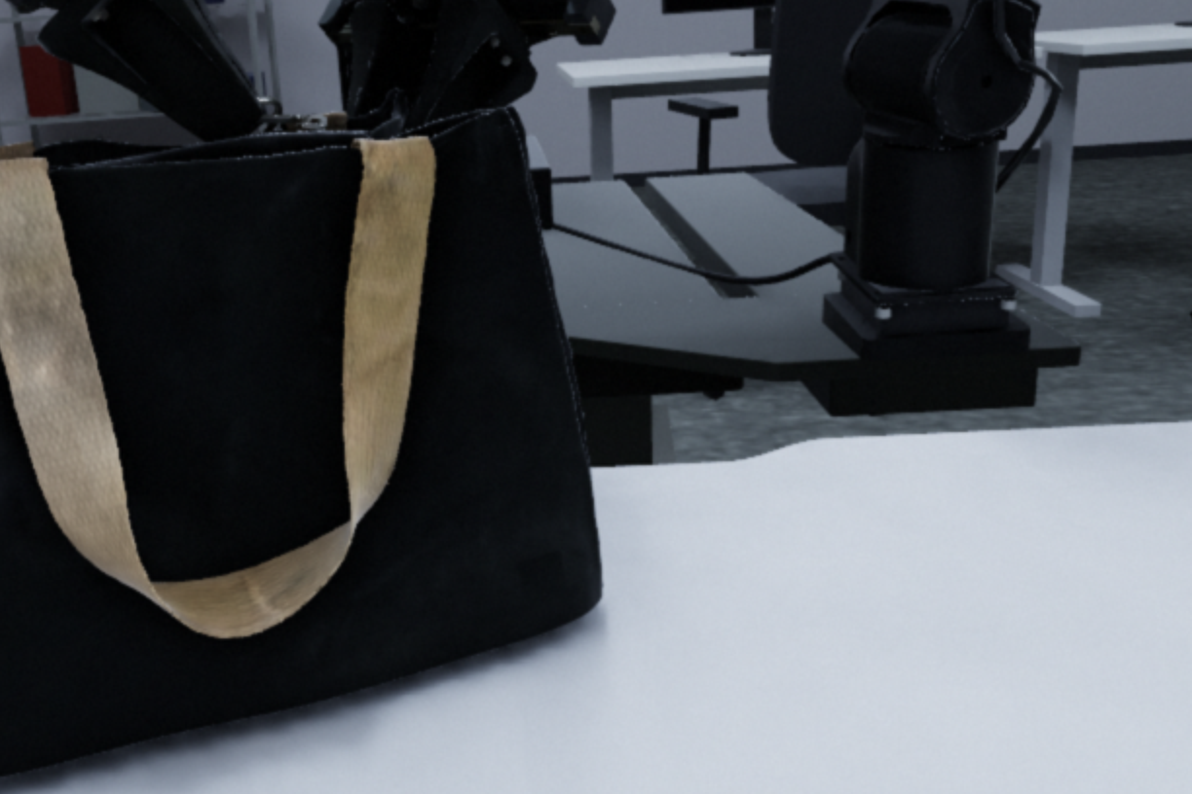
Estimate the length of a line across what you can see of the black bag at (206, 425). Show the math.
True span ≈ 19.0 cm
Endpoints: (170, 146), (244, 719)
Span in the image = √((244 - 170)² + (719 - 146)²) = 578 px
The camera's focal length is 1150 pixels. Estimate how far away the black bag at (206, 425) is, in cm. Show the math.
Distance = focal length · true span / span in the image = 1150 · 19.0 / 578 = 37.8 cm
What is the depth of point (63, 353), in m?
0.35
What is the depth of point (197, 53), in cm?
41.2
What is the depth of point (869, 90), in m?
0.66
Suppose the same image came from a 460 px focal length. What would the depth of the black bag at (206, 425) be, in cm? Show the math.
Distance = focal length · true span / span in the image = 460 · 19.0 / 578 = 15.1 cm
